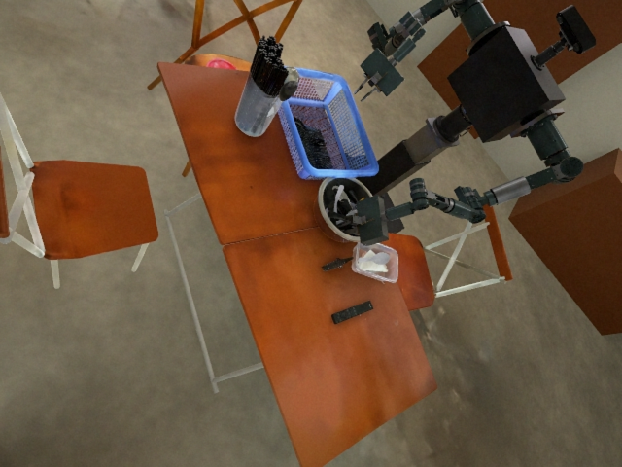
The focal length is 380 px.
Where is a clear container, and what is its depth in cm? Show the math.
Location: (250, 115)
Edge pixels: (241, 96), (274, 116)
Size in the image = √((274 − 241)² + (116 − 96)²) = 39 px
Actual size ≈ 12.6 cm
Depth = focal length × actual size / size in the image = 380 × 12.6 / 39 = 122.8 cm
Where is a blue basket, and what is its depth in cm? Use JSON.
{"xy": [308, 169], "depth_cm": 127.8}
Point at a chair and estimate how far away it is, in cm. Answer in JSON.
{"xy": [62, 198], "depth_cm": 127.5}
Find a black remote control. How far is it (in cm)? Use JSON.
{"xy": [336, 317], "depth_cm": 124.9}
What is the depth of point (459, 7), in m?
1.49
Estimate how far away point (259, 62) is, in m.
1.13
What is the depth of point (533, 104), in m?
1.33
